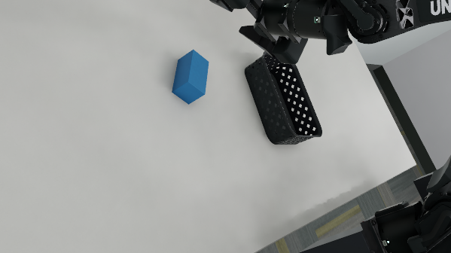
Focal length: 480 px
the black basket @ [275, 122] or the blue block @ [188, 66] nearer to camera blue block
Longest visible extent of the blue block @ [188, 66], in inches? 3.7
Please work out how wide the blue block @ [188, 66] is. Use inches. 2.2
